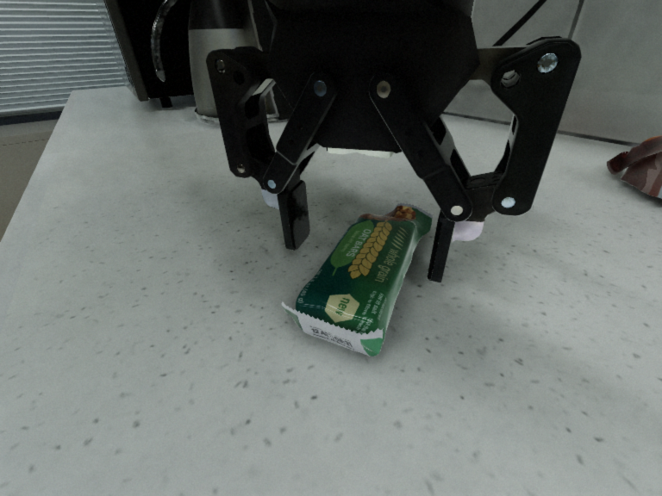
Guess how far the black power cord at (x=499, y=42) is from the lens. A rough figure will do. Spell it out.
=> thirty-nine centimetres
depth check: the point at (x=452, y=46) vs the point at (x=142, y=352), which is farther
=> the point at (x=142, y=352)
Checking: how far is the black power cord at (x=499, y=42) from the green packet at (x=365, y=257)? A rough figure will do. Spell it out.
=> forty centimetres
